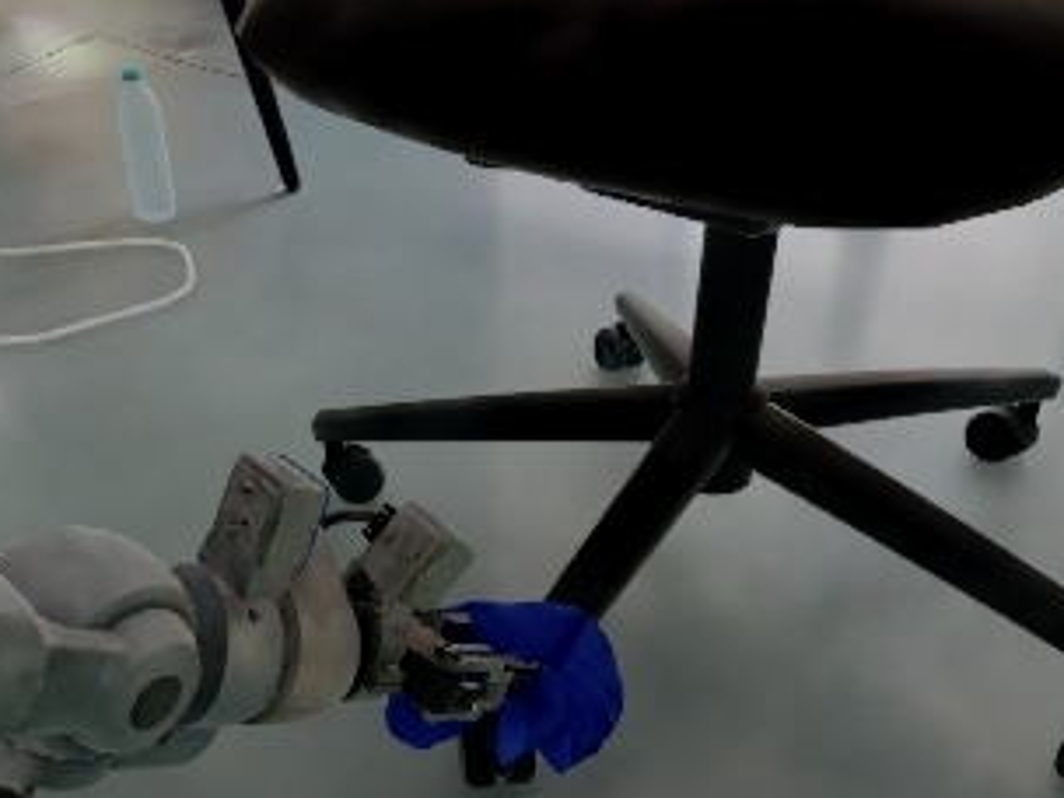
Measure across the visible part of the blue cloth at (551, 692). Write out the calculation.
Physical size ≈ 10.6 cm
Opposite edges: (519, 602), (577, 765)
Size in the image = √((577 − 519)² + (765 − 602)²) = 173 px
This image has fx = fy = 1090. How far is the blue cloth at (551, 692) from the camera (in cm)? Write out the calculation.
Distance = focal length × physical size ÷ size in the image = 1090 × 10.6 ÷ 173 = 66.8 cm
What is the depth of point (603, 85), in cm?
46.0
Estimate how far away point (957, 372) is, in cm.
92.0
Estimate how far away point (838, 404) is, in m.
0.864
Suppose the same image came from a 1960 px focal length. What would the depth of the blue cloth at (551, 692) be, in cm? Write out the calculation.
Distance = focal length × physical size ÷ size in the image = 1960 × 10.6 ÷ 173 = 120.1 cm
